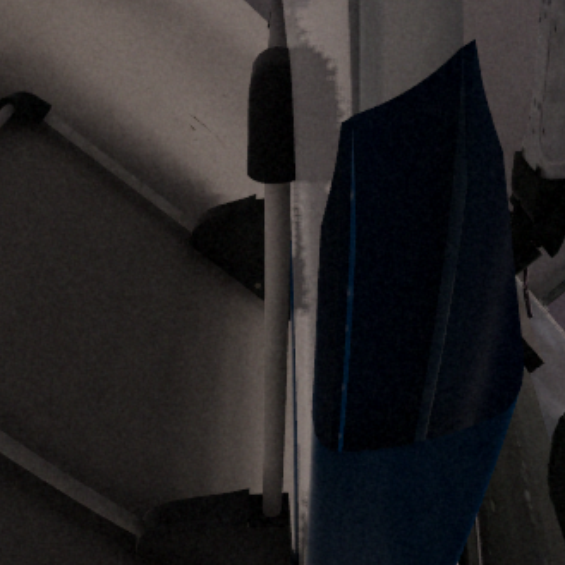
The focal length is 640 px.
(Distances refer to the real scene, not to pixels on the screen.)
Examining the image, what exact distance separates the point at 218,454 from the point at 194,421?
0.014m

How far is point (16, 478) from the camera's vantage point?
0.483 feet

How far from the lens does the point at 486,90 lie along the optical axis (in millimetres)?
889

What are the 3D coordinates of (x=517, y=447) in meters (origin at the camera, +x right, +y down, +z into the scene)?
(0.179, 0.128, 0.454)

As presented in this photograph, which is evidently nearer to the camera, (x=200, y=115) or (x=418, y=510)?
(x=418, y=510)

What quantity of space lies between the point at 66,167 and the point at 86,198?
0.017 m

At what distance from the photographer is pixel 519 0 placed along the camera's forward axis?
2.696 ft

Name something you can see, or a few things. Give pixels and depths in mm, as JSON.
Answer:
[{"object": "whiteboard stand", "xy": [225, 534], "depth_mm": 151}]

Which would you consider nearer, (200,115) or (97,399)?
(97,399)

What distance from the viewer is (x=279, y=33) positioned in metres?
0.141

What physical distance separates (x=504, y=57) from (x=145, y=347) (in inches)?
32.48

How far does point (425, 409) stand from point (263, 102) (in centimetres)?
8.7

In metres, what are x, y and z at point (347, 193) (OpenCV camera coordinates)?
(0.002, -0.003, 0.019)

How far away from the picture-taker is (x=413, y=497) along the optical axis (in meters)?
0.019

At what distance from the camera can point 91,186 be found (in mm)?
255

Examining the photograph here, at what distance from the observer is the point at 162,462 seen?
0.624 feet

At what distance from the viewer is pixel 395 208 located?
19 millimetres

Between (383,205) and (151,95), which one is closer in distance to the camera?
(383,205)
